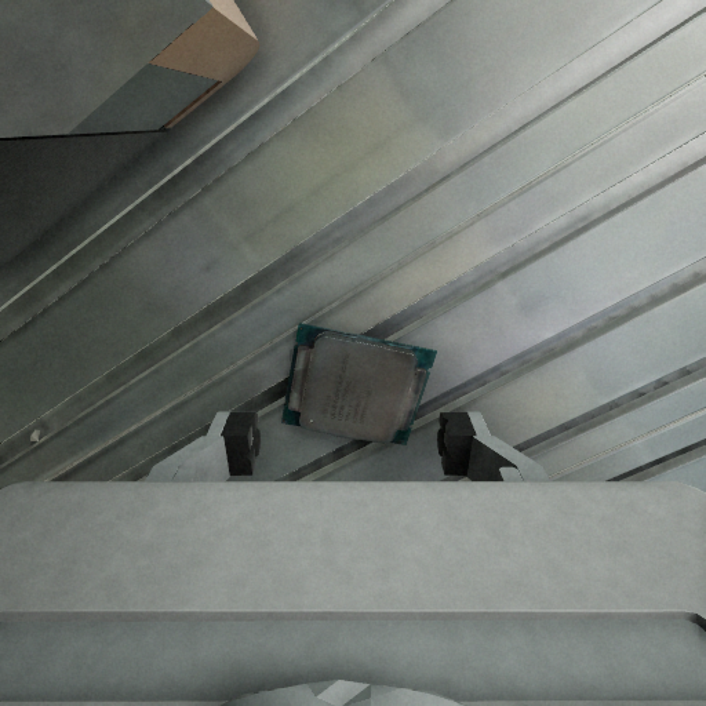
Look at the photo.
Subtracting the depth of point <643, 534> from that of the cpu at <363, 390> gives seven centimetres.
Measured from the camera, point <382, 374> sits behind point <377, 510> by six centimetres.
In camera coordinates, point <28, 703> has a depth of eight centimetres.
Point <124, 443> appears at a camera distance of nineteen centimetres.
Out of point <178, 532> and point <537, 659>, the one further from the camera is point <178, 532>.
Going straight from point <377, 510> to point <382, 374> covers seven centimetres.
